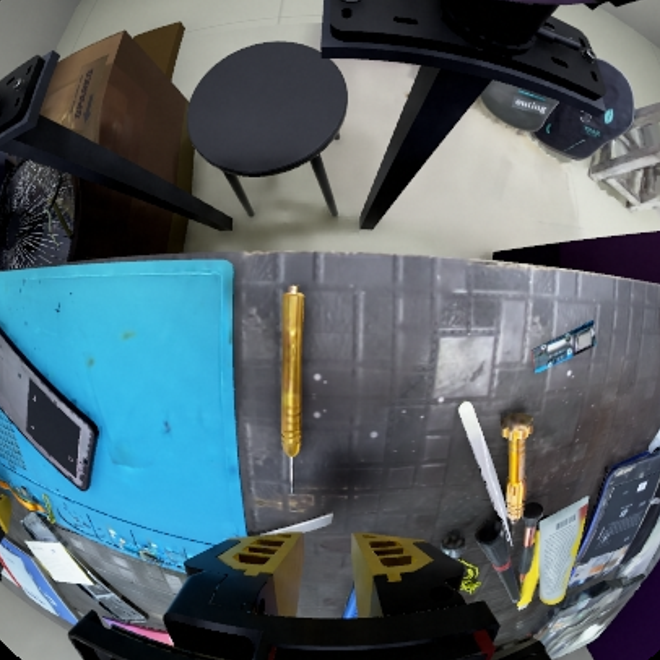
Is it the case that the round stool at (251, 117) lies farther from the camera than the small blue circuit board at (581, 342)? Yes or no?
yes
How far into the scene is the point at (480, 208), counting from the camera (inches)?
37.2 in
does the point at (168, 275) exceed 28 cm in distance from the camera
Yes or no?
no
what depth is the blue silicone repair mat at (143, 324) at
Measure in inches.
6.3 in
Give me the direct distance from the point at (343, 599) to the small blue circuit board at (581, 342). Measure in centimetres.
25.8 cm
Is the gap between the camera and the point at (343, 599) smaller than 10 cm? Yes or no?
no
